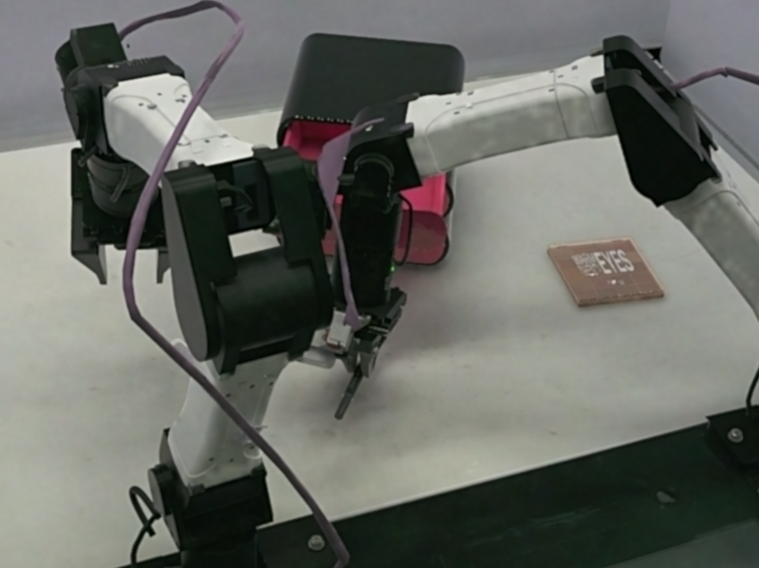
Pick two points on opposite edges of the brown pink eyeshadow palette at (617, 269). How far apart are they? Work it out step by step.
Physical size ≈ 10.7 cm
Edges: (560, 276), (650, 266)
Size in pixels = √((650 - 560)² + (276 - 266)²) = 91 px
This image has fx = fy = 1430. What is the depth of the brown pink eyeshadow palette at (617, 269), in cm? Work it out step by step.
Distance from the camera = focal length × physical size / size in pixels = 1430 × 10.7 / 91 = 168.1 cm
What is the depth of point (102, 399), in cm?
141.7
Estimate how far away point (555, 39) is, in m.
2.04
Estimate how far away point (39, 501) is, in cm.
130.4
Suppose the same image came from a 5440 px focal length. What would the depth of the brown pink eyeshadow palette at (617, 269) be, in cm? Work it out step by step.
Distance from the camera = focal length × physical size / size in pixels = 5440 × 10.7 / 91 = 639.6 cm
